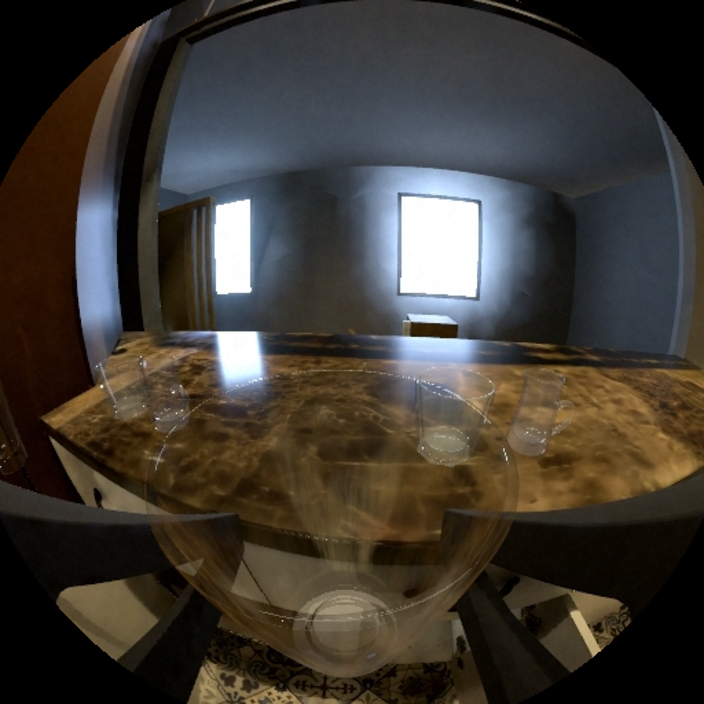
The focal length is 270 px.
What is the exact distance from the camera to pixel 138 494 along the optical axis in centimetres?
19.4

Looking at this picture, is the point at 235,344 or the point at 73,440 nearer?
the point at 73,440

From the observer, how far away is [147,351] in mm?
608

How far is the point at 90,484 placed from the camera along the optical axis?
9.36 inches

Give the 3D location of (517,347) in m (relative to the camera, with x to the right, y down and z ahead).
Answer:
(0.475, -0.014, 0.669)

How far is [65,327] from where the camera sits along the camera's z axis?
292mm

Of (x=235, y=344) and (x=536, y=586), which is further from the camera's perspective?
(x=235, y=344)

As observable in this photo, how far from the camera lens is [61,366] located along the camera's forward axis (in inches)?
11.20

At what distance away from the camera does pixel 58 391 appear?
27.5 centimetres

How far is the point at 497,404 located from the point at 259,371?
416 mm

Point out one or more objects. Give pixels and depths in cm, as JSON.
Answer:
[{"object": "clear glass container", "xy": [538, 384], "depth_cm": 22.1}, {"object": "clear glass tumbler", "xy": [120, 377], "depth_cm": 26.2}]

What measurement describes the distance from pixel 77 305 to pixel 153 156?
2.529 feet

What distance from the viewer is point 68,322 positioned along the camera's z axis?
29.8cm

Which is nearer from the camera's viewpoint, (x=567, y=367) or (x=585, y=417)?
(x=585, y=417)

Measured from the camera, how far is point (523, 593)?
0.600 feet

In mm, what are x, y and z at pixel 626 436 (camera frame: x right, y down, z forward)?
(393, 121, 225)

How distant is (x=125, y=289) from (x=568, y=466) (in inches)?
55.23

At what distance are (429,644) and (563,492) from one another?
0.89 m
